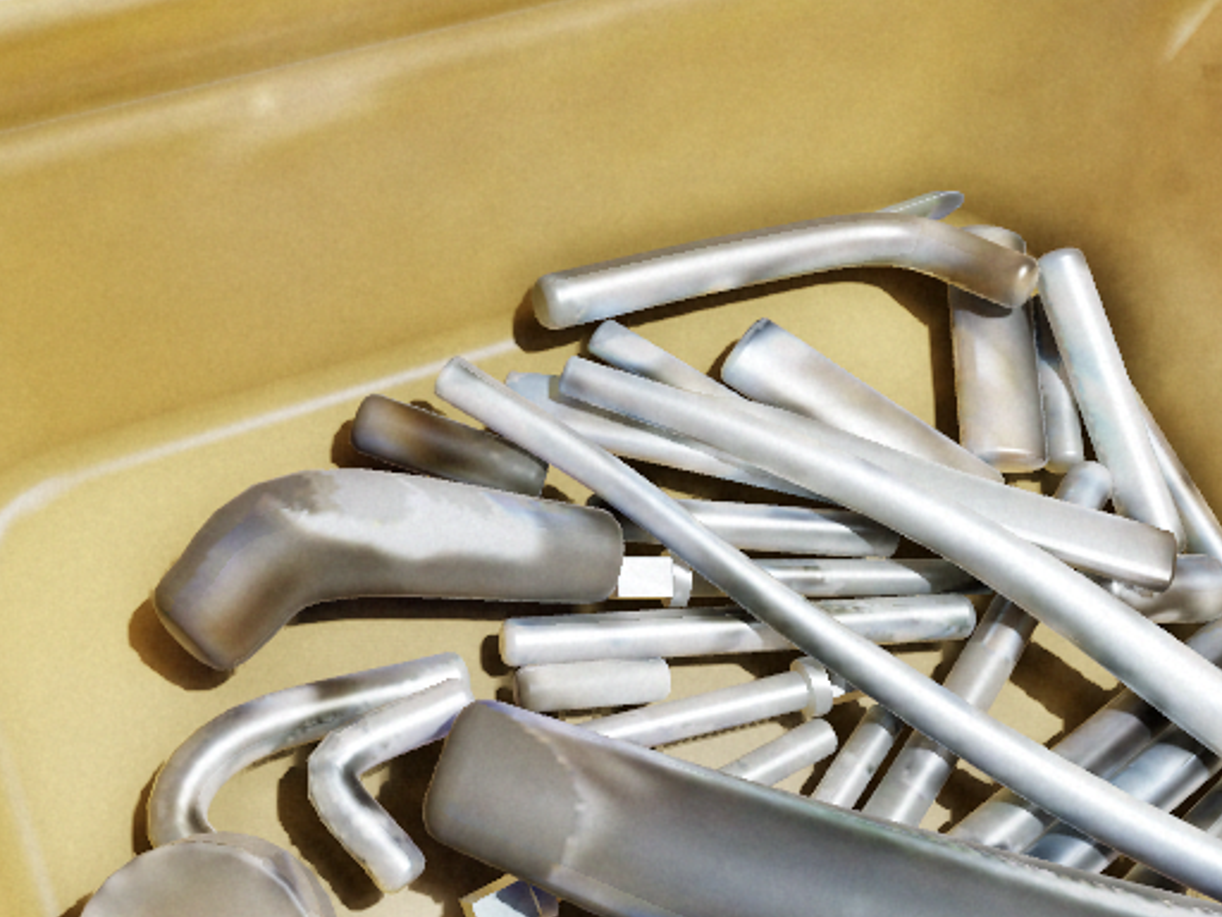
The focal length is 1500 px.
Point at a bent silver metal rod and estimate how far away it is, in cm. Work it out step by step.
Location: (939, 247)
Edges: (537, 278), (1030, 255)
Apparent span = √((1030 − 537)² + (278 − 255)²) = 494 px
Actual span ≈ 6.9 cm
Depth = focal length × actual span ÷ apparent span = 1500 × 6.9 ÷ 494 = 21.0 cm
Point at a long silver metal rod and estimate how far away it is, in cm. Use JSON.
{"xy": [1106, 822], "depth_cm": 17.6}
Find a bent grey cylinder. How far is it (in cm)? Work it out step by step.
Location: (562, 557)
Edges: (153, 590), (602, 508)
Apparent span = √((602 − 153)² + (590 − 508)²) = 456 px
Actual span ≈ 5.5 cm
Depth = focal length × actual span ÷ apparent span = 1500 × 5.5 ÷ 456 = 18.1 cm
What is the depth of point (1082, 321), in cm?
20.5
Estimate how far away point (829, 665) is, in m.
0.182
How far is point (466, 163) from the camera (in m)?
0.179
